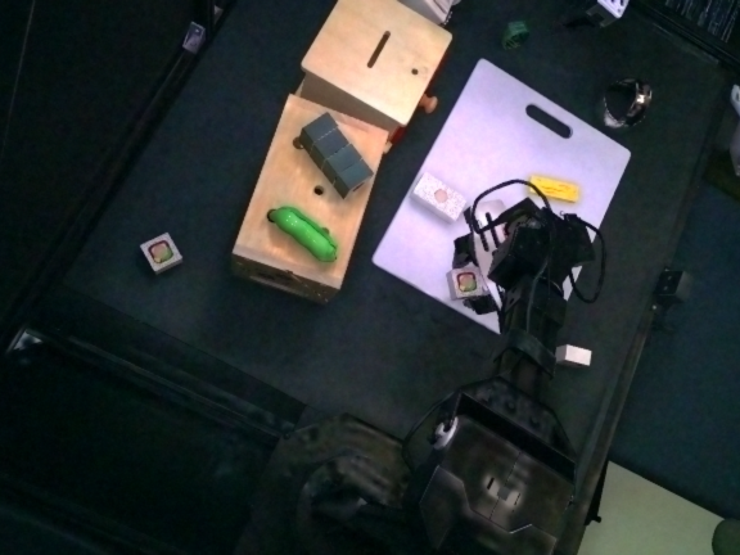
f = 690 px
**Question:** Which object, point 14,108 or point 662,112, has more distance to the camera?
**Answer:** Point 662,112, I'd say.

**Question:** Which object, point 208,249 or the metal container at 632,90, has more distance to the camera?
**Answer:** The metal container at 632,90, I'd say.

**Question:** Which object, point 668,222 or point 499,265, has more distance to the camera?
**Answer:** Point 668,222, I'd say.

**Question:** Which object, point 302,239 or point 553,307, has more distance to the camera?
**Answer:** Point 302,239, I'd say.

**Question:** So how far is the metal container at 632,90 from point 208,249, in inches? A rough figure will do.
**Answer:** roughly 27 inches

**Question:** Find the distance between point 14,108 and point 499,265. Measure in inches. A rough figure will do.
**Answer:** Roughly 17 inches in a straight line.

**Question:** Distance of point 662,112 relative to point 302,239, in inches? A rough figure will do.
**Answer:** I'd say 26 inches.

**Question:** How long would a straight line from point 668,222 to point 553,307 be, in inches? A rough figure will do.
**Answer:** roughly 22 inches

